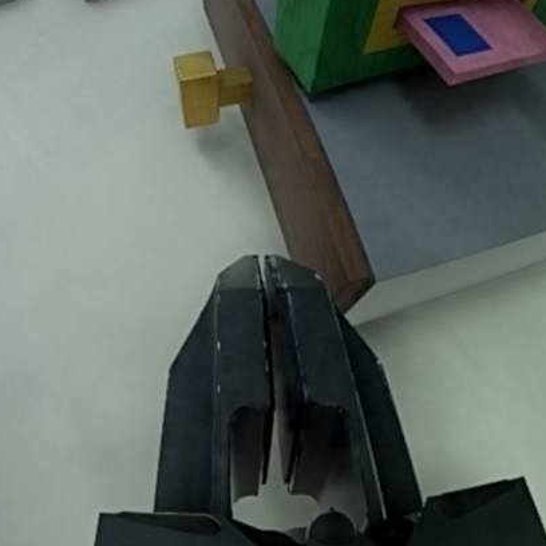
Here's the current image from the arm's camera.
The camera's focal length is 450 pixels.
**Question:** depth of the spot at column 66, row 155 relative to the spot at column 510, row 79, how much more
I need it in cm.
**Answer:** 3.3 cm

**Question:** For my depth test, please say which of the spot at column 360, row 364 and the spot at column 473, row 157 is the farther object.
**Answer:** The spot at column 473, row 157

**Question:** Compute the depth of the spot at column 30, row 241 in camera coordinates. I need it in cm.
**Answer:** 13.8 cm

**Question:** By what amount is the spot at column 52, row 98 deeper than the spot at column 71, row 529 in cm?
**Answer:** 5.0 cm

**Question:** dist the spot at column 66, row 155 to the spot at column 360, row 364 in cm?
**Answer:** 13.4 cm

